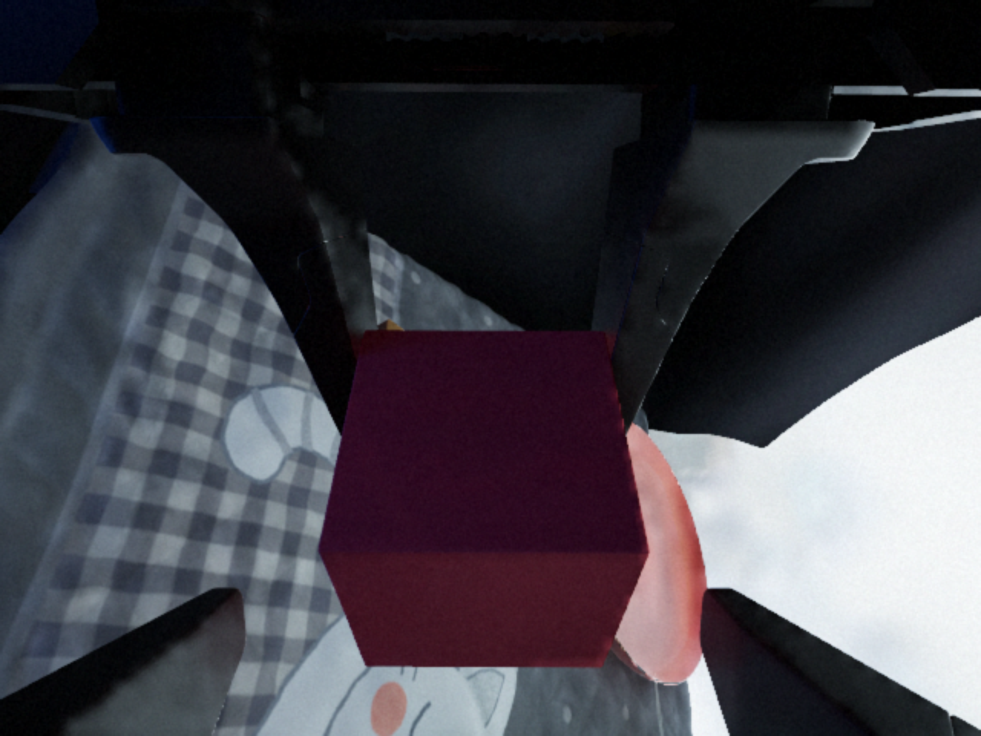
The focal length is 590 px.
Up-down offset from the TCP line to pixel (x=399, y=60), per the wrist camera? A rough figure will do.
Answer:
Up: 9 cm
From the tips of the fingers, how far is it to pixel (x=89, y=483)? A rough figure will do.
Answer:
18 cm
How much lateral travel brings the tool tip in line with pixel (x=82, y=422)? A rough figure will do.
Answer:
Left: 14 cm
